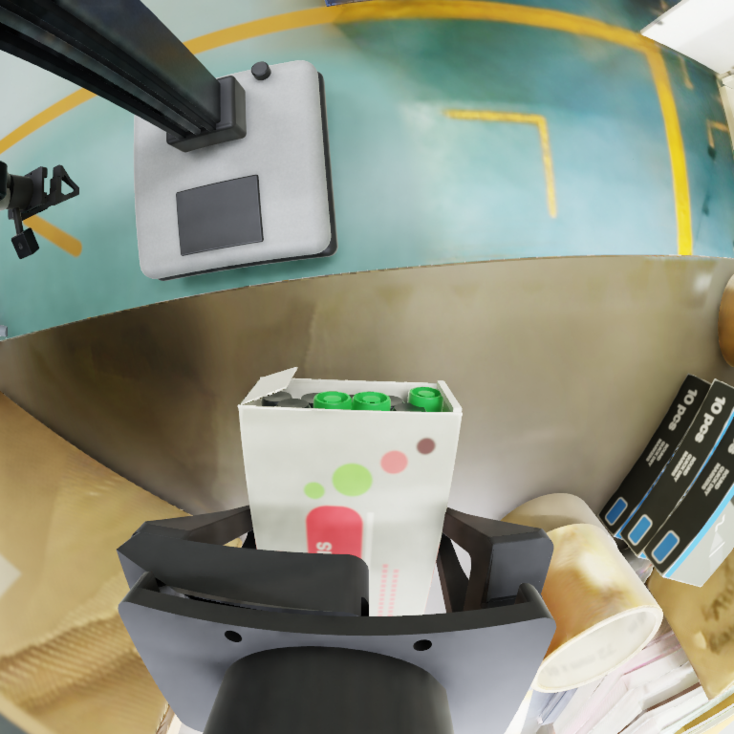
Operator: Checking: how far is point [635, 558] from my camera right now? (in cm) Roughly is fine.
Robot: 24
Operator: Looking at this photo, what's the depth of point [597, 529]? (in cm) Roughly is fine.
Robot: 19
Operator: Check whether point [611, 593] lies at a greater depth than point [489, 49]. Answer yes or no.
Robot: no
